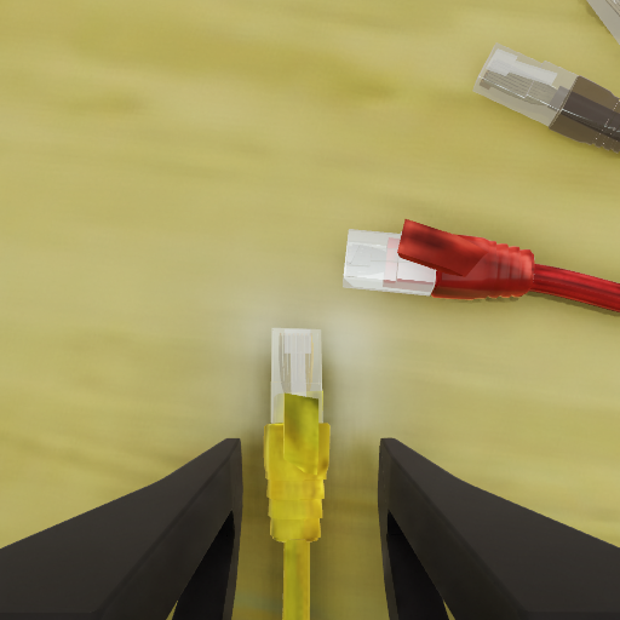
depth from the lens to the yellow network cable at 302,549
Around 14.3cm
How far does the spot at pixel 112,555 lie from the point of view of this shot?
Around 6.4cm
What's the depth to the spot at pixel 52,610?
Around 5.2cm
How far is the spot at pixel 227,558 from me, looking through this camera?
Around 11.1cm
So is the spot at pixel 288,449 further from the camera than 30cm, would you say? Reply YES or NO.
NO
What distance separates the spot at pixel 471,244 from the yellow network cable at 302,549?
Around 7.8cm
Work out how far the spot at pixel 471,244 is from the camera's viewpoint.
Around 15.5cm
